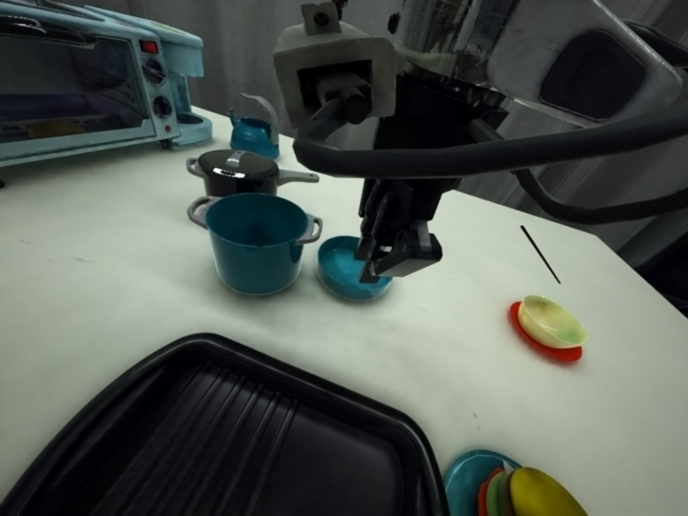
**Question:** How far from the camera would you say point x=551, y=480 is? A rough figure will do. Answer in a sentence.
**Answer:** The camera sees point x=551, y=480 at a depth of 0.17 m.

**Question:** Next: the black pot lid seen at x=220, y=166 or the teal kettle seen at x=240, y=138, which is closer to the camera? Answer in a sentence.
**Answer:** Between the black pot lid seen at x=220, y=166 and the teal kettle seen at x=240, y=138, the one closer to the camera is the black pot lid.

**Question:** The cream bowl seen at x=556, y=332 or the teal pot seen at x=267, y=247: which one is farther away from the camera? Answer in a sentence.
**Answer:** Ranking the cream bowl seen at x=556, y=332 and the teal pot seen at x=267, y=247 by depth, the farther comes out as the cream bowl.

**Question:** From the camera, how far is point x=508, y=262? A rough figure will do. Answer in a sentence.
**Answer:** Point x=508, y=262 has a depth from the camera of 0.49 m.

